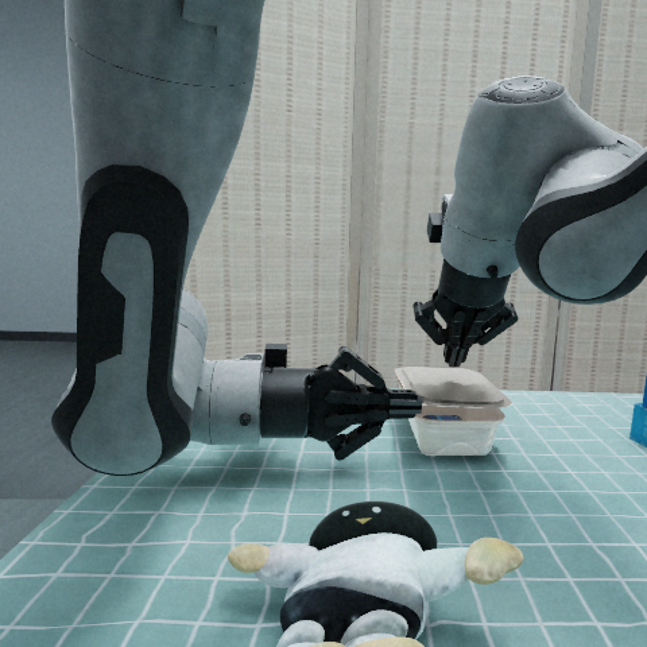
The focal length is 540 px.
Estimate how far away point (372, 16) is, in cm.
117.1
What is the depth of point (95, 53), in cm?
29.5
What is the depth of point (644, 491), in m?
0.576
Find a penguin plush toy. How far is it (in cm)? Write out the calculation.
Pixel: (356, 554)
Opposite edges: (255, 574), (506, 574)
Apparent size = 506 − 255 = 251 px
Actual size ≈ 17.1 cm
Depth = focal length × actual size / apparent size = 540 × 17.1 / 251 = 36.8 cm
